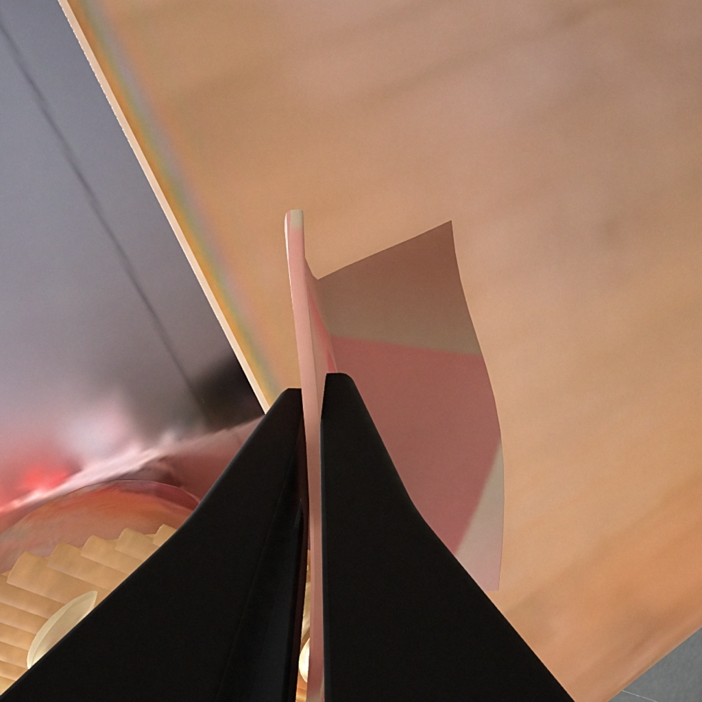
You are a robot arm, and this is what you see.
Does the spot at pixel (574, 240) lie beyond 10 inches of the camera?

No

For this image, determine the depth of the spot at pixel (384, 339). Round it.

4 inches

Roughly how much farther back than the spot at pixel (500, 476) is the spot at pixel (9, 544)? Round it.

16 inches

